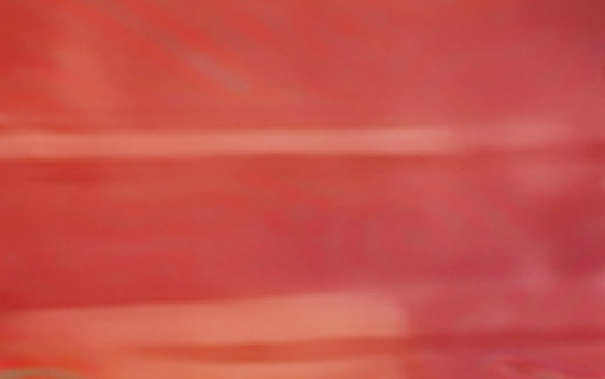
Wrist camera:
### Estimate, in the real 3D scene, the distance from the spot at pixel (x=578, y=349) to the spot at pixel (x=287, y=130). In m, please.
Close to 0.066 metres.

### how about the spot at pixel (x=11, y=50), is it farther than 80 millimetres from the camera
yes

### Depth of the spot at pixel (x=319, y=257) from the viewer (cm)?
Estimated at 18.9 centimetres.

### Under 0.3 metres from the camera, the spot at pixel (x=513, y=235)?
yes

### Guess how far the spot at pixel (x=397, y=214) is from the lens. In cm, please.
About 18.4 centimetres.

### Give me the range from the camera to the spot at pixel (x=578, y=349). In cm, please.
Roughly 20.2 centimetres.

